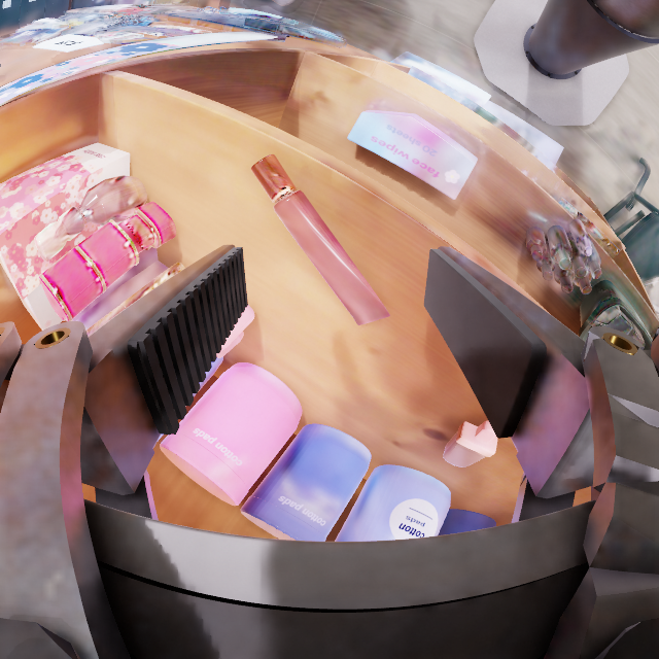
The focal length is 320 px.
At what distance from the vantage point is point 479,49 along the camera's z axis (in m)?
0.70

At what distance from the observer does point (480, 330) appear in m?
0.06

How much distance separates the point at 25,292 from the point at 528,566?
32.3 centimetres

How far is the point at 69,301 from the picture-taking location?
6.79 inches

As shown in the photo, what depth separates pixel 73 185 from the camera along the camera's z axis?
7.09 inches

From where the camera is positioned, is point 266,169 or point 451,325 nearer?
point 451,325

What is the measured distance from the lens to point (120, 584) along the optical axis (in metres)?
0.01

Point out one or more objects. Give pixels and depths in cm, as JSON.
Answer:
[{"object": "pink segmented tube", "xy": [100, 264], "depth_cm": 19.1}, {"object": "rounded translucent bottle", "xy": [113, 193], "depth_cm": 20.4}, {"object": "pink lip gloss tube", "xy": [300, 221], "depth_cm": 16.8}]

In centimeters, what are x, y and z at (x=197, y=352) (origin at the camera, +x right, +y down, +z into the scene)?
(-2.8, 0.5, 6.5)

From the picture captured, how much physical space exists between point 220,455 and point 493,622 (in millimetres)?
276

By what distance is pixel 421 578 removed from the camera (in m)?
0.02

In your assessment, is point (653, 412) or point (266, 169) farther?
point (266, 169)

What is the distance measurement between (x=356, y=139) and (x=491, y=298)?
0.45 metres

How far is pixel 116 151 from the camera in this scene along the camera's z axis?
21.2cm

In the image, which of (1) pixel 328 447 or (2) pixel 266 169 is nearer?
(2) pixel 266 169

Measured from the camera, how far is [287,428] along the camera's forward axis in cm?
31.1

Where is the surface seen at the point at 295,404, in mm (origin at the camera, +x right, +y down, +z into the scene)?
(-35, 76, 321)

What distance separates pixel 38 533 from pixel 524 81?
1264 mm
